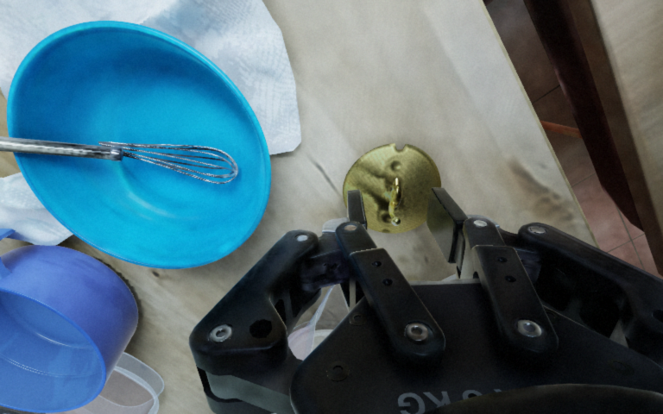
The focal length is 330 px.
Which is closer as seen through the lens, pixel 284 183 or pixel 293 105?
pixel 293 105

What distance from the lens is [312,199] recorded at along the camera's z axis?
20.2cm

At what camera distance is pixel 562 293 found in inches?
4.67

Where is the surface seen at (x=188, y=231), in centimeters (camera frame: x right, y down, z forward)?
(-8.4, 1.5, 19.2)

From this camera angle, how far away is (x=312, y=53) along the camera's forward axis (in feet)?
0.55

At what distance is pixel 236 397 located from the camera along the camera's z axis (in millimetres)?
84

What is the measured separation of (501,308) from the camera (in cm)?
8.0

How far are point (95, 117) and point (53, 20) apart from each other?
4.6 centimetres

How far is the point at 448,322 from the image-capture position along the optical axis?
0.280 feet

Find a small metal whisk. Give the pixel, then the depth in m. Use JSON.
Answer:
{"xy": [102, 151], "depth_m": 0.154}

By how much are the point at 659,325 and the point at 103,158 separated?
0.21m

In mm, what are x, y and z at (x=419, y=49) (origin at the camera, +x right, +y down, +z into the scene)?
(44, -80, 165)

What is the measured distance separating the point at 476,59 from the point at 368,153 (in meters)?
0.07

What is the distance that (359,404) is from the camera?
66mm

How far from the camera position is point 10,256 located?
19.6 centimetres

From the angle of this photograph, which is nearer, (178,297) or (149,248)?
(149,248)

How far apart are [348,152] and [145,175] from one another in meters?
0.12

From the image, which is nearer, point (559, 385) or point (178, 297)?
point (559, 385)
